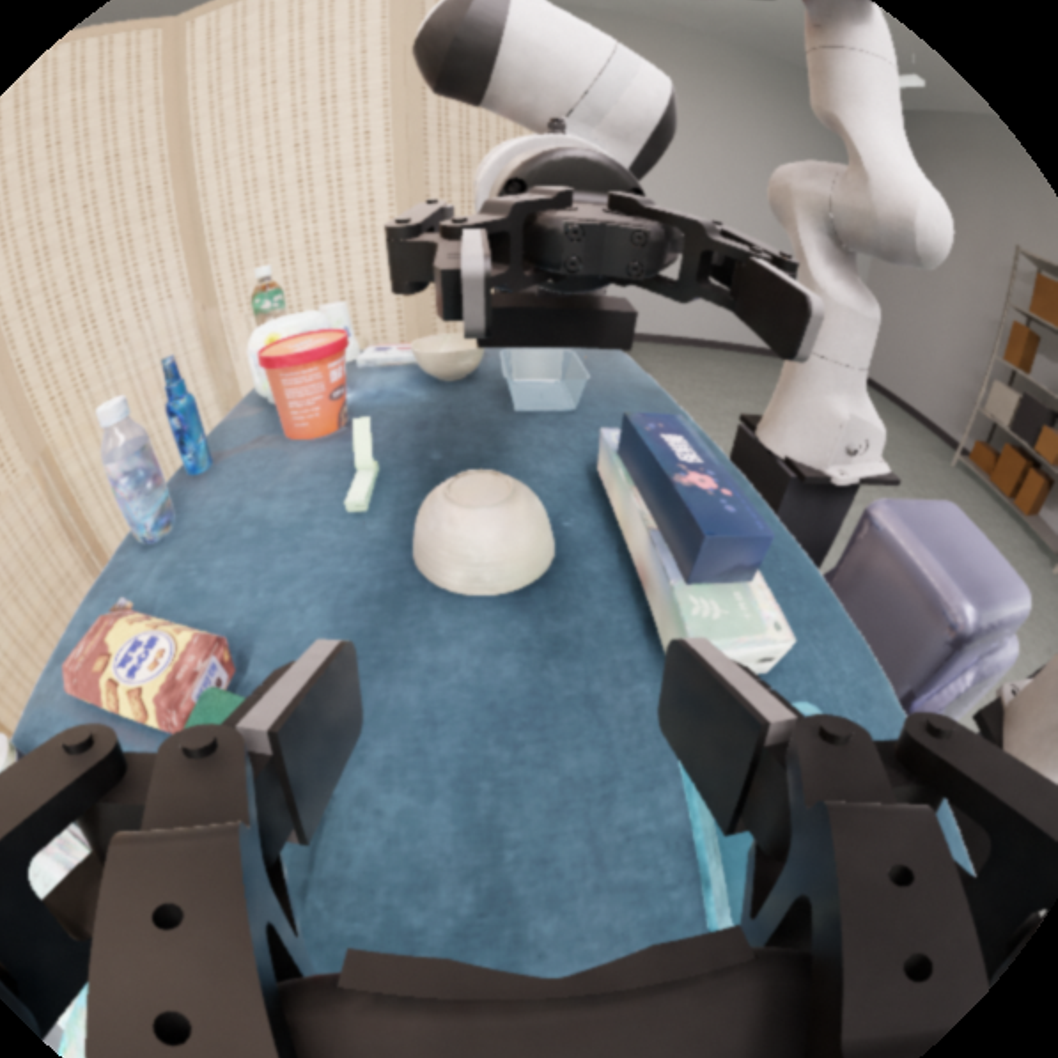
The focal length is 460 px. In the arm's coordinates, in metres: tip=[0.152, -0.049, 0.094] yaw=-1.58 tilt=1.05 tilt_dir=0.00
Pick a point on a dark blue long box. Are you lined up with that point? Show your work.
Dark blue long box: at (718, 532)
Where the gripper would land if lowered vertically: (505, 851)
Offset right in the picture ≈ 0.128 m
Offset up in the picture ≈ 0.145 m
Picture right, in the arm's axes = (cos(yaw), sin(yaw)) = (cos(-1.58), sin(-1.58)) = (-0.009, -1.000)
Picture up, in the arm's axes = (-sin(yaw), cos(yaw)) = (1.000, -0.009)
Move = offset right × picture right + offset up × picture up = 0.128 × (-0.009, -1.000) + 0.145 × (1.000, -0.009) = (0.144, -0.129) m
Target = tip + move = (0.152, -0.049) + (0.144, -0.129) = (0.296, -0.178) m
Length of the move = √(0.144² + (-0.129)²) = 0.193 m
Lined up (within 0.02 m)? 0.193 ≥ 0.02, so no
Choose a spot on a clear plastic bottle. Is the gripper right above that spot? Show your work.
Clear plastic bottle: at (130, 472)
Where the gripper would land if lowered vertically: (505, 851)
Offset right in the picture ≈ -0.343 m
Offset up in the picture ≈ 0.248 m
Picture right, in the arm's axes = (cos(yaw), sin(yaw)) = (cos(-1.58), sin(-1.58)) = (-0.009, -1.000)
Picture up, in the arm's axes = (-sin(yaw), cos(yaw)) = (1.000, -0.009)
Move = offset right × picture right + offset up × picture up = -0.343 × (-0.009, -1.000) + 0.248 × (1.000, -0.009) = (0.251, 0.341) m
Target = tip + move = (0.152, -0.049) + (0.251, 0.341) = (0.403, 0.292) m
Length of the move = √(0.251² + 0.341²) = 0.423 m
Lined up (within 0.02 m)? 0.423 ≥ 0.02, so no
